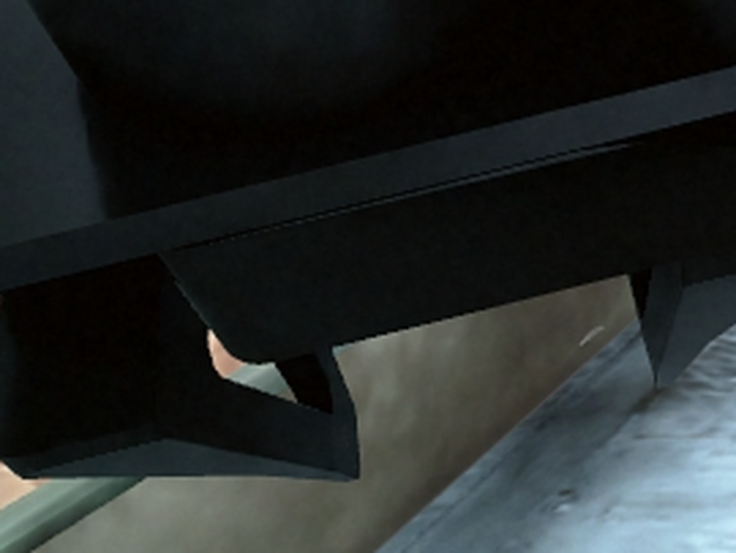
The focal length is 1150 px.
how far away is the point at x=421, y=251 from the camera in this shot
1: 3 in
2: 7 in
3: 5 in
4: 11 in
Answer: 3
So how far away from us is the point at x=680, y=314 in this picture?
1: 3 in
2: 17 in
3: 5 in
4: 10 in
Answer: 3
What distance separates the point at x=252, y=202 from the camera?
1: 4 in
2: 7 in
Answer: 1
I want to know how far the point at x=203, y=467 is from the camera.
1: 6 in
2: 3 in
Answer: 1
